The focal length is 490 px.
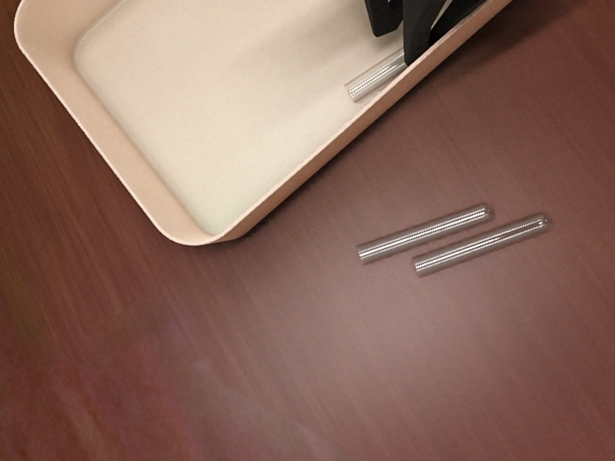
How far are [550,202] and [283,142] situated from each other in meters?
0.148

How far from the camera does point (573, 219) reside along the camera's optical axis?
9.74 inches

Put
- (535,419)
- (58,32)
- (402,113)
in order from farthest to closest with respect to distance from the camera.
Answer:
(58,32) → (402,113) → (535,419)

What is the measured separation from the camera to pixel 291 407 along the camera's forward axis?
0.265m

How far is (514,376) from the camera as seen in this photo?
0.245m

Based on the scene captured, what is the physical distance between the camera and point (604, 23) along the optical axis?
0.254 metres

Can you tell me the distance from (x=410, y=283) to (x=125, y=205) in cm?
17.3

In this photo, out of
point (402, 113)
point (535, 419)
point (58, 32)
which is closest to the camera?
point (535, 419)

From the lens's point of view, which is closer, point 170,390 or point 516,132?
point 516,132

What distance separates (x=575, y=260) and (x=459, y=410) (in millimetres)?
97

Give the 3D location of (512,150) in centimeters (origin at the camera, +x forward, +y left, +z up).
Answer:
(25.7, -11.0, 4.3)

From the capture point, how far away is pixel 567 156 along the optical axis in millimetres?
251

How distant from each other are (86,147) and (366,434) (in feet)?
0.772

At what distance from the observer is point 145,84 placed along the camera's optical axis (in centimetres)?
29.8

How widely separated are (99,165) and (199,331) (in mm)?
119

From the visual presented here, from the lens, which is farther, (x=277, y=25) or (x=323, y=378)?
(x=277, y=25)

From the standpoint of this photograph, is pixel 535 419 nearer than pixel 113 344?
Yes

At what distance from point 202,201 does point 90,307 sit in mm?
92

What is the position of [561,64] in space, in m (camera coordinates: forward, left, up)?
(0.257, -0.137, 0.090)

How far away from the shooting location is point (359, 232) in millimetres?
268

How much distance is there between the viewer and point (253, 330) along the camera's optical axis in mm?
274

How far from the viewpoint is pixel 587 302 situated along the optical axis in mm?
242

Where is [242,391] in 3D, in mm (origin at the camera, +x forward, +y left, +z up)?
(271, 36, -88)
